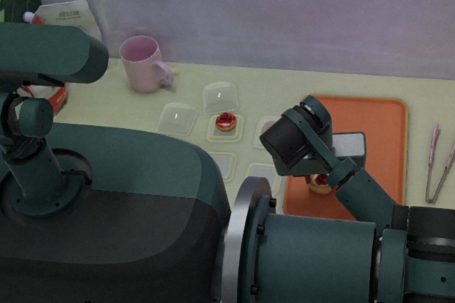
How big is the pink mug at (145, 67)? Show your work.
True span ≈ 12.0 cm
Opposite edges: (132, 37), (155, 90)
Span in pixels = √((155 − 132)² + (90 − 37)²) = 58 px
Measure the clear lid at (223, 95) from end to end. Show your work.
True span ≈ 7.1 cm
Opposite edges: (202, 99), (236, 94)
Span in pixels = √((236 − 202)² + (99 − 94)²) = 34 px
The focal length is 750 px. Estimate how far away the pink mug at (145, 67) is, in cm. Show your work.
Distance from the camera = focal length × true span ÷ span in pixels = 750 × 12.0 ÷ 58 = 155.2 cm
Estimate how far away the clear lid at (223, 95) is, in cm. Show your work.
Distance from the camera = focal length × true span ÷ span in pixels = 750 × 7.1 ÷ 34 = 156.6 cm
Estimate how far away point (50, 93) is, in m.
1.50
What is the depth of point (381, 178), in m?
1.39
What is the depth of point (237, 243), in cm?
69.6
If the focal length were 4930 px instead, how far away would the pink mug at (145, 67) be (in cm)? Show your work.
Distance from the camera = focal length × true span ÷ span in pixels = 4930 × 12.0 ÷ 58 = 1020.0 cm
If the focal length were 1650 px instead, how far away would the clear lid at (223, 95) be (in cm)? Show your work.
Distance from the camera = focal length × true span ÷ span in pixels = 1650 × 7.1 ÷ 34 = 344.6 cm
